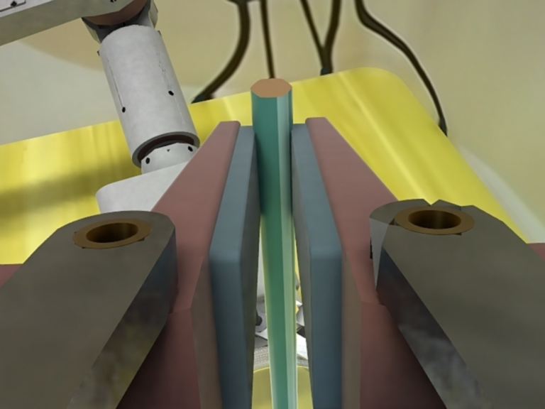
<question>Of the two, point 177,284 and point 323,165, which one is farther back?</question>
<answer>Point 323,165 is more distant.</answer>
<question>ok so point 120,1 and point 294,120, which one is further away from the camera in this shot</question>
<answer>Point 294,120, by depth.</answer>
<question>distance camera point 199,389</question>
<answer>That's 1.7 inches.</answer>
<question>distance from camera to point 258,101?</question>
<answer>The camera is 3.8 inches from point 258,101.</answer>
